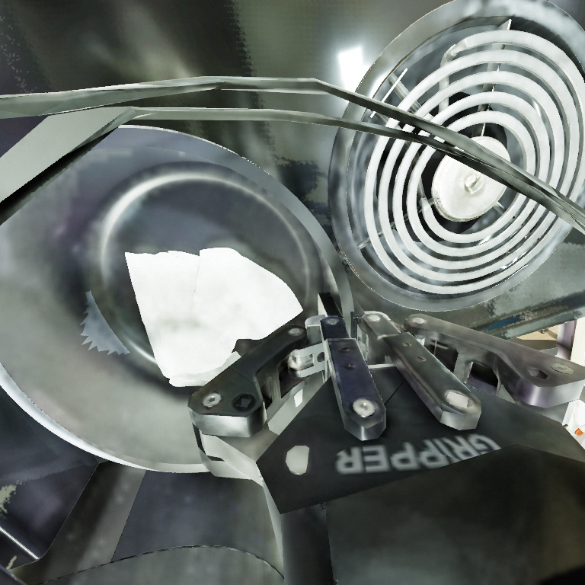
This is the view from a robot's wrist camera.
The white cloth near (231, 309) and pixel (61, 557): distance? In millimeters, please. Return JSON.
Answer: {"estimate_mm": 241}
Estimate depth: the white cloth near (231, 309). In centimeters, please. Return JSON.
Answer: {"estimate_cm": 21}
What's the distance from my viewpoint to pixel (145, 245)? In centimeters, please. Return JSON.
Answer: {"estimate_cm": 20}
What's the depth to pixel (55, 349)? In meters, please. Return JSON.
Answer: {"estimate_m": 0.17}
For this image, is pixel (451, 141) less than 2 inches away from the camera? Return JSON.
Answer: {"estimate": false}
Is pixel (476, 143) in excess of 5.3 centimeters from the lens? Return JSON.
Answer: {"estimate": true}
